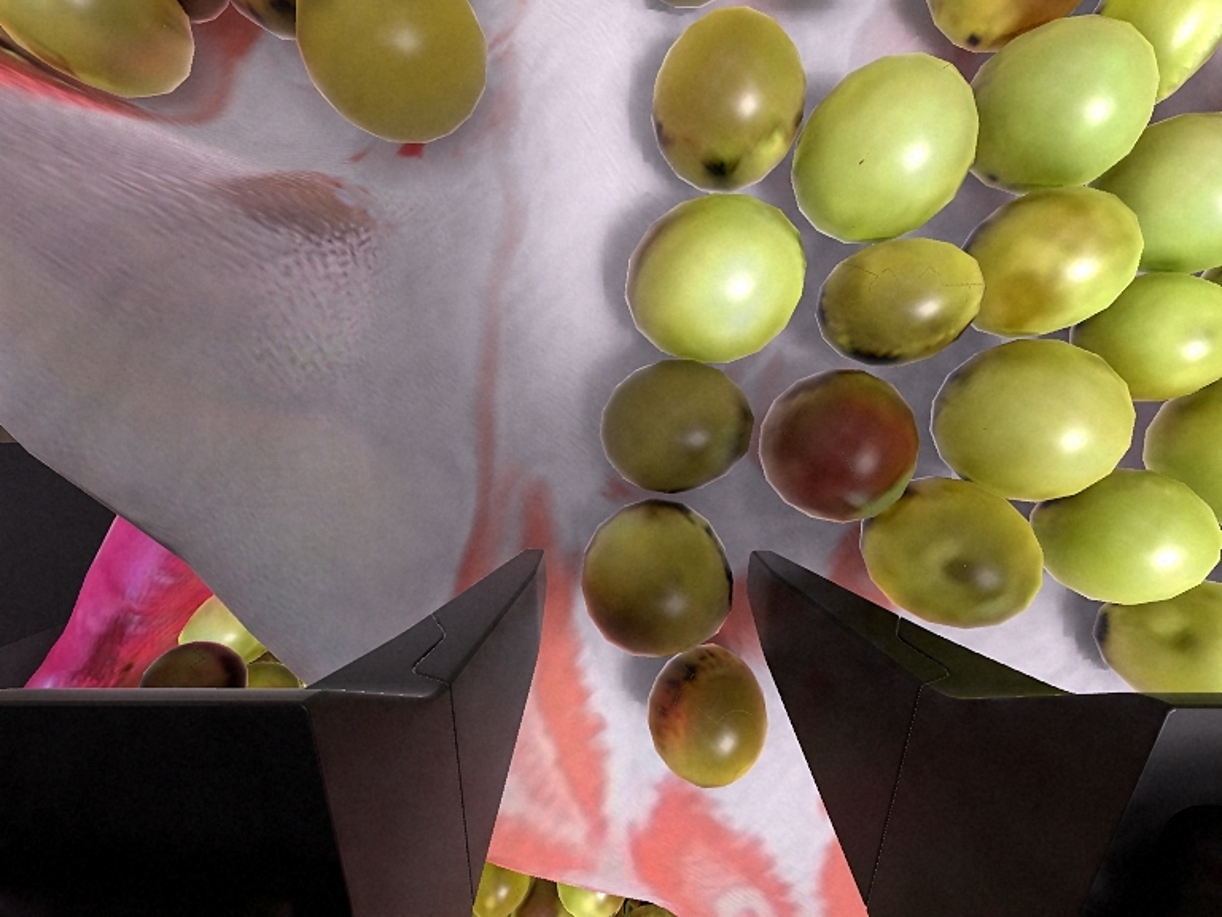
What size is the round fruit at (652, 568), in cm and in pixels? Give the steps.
Actual size ≈ 3.1 cm
Edge pixels: (634, 503), (677, 654)
Size in the image = √((677 - 634)² + (654 - 503)²) = 157 px
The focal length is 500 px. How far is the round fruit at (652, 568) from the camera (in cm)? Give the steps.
Distance = focal length · actual size / size in the image = 500 · 3.1 / 157 = 9.9 cm
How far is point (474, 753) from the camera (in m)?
0.066
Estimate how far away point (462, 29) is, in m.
0.091
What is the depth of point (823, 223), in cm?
10.8
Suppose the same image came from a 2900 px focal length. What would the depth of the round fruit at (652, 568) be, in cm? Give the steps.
Distance = focal length · actual size / size in the image = 2900 · 3.1 / 157 = 57.3 cm
